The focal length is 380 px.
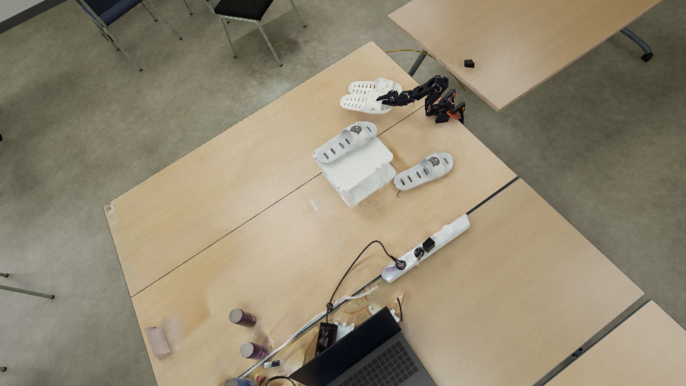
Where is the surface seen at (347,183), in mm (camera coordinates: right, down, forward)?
(18, -39, 1506)

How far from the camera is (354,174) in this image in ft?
4.976

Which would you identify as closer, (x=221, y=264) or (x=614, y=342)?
(x=614, y=342)

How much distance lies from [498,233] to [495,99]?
0.655 m

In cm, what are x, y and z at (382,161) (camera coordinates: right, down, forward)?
(15.6, -12.7, 151.3)

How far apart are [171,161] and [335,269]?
6.428 feet

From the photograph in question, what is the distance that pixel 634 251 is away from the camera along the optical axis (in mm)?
1973

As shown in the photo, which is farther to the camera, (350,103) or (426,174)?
(350,103)

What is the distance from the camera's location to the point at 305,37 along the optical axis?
3246 millimetres

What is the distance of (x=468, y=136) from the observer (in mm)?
1668

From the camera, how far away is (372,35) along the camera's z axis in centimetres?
309.4

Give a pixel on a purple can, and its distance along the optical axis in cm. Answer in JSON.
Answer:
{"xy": [260, 349], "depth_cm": 137.9}

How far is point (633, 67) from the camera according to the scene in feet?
8.068

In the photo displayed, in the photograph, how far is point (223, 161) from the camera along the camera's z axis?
1.895 meters

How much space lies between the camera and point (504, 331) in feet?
4.251

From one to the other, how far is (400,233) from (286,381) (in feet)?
2.251

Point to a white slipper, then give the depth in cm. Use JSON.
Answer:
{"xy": [369, 103], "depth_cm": 170.8}

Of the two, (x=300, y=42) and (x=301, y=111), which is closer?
(x=301, y=111)

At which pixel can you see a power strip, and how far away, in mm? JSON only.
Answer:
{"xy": [456, 226], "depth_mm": 1451}

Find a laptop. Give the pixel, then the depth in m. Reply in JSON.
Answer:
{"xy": [359, 374], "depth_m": 1.320}

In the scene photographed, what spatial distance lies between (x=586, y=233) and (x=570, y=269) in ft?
2.973
